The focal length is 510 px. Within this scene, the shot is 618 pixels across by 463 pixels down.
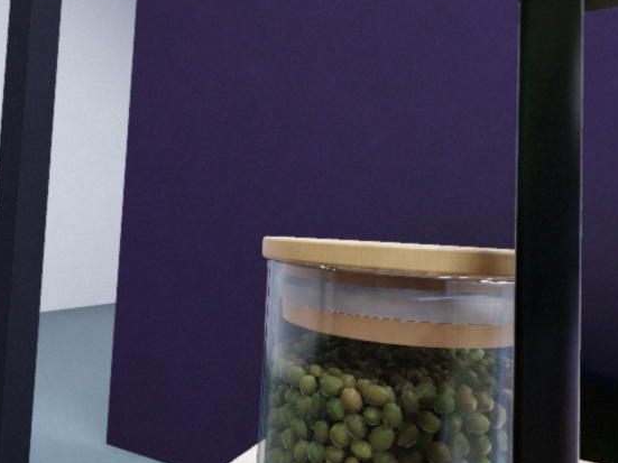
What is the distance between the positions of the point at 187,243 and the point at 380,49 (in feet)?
2.373

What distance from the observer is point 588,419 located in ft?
3.358

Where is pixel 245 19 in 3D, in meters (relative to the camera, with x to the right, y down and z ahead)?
(-0.177, -0.581, 1.371)

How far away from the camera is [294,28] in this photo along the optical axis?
4.287 ft

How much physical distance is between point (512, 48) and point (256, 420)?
1.055 metres

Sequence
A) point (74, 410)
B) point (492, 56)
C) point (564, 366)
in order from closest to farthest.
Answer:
point (564, 366), point (492, 56), point (74, 410)

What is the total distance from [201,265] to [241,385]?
0.337m

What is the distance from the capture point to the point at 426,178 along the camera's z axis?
3.791ft

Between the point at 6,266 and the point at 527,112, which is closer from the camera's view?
the point at 527,112

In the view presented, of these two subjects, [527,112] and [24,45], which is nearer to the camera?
[527,112]

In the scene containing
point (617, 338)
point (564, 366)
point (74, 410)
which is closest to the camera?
point (564, 366)

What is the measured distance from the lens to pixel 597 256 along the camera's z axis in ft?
3.349

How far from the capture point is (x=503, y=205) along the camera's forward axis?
3.575 ft

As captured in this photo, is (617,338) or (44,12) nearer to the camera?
(617,338)

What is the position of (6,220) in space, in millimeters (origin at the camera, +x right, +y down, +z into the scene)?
(-697, -27, 1127)

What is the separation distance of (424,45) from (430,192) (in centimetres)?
33.4

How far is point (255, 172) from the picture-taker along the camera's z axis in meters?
1.344

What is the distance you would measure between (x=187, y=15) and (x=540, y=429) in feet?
5.149

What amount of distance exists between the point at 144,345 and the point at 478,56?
115.8 cm

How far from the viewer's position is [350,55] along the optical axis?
48.80 inches

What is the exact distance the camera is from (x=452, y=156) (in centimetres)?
113.4

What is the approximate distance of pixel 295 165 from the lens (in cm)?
129.5

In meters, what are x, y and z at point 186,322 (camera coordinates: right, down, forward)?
(-0.344, 0.252, 1.417)
